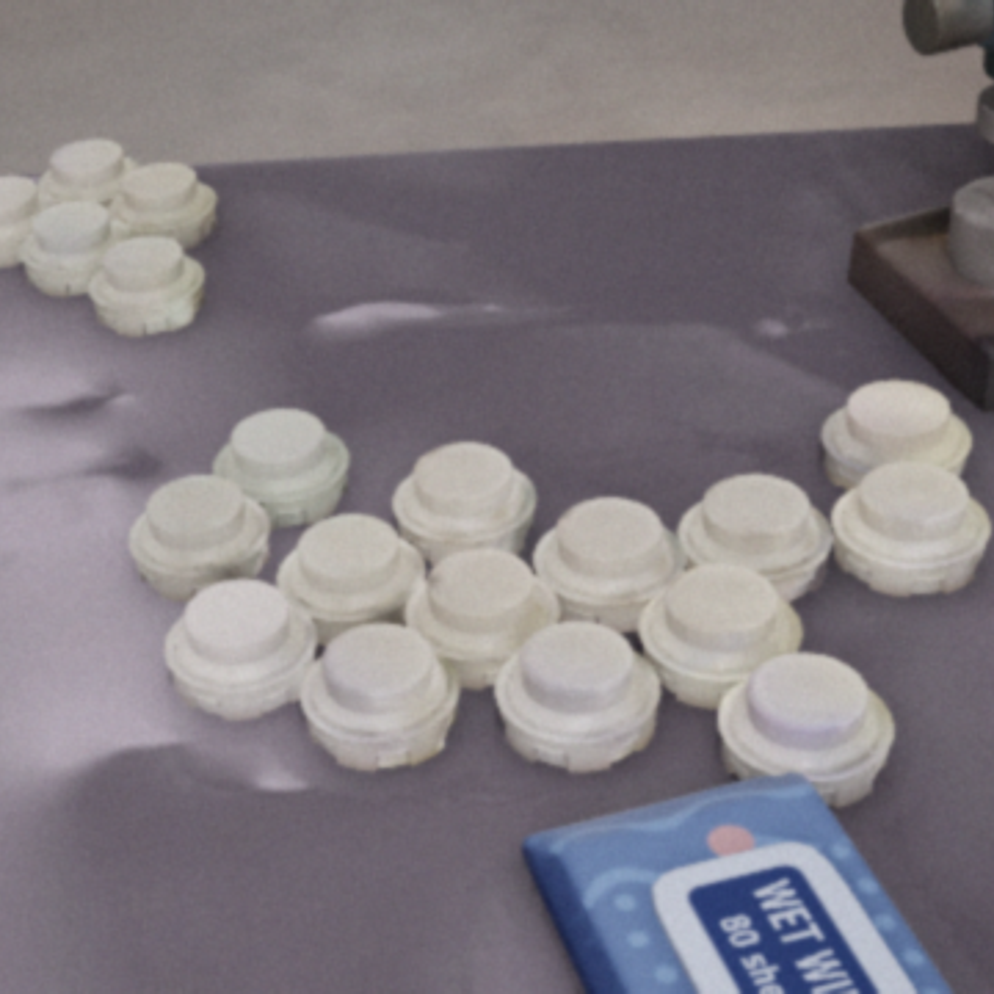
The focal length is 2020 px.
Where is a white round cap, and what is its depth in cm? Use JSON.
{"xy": [920, 553], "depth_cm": 85.5}
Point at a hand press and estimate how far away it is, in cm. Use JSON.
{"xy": [962, 271], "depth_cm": 100.2}
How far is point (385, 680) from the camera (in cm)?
80.8
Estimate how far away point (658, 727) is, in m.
0.82
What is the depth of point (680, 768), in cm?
79.6
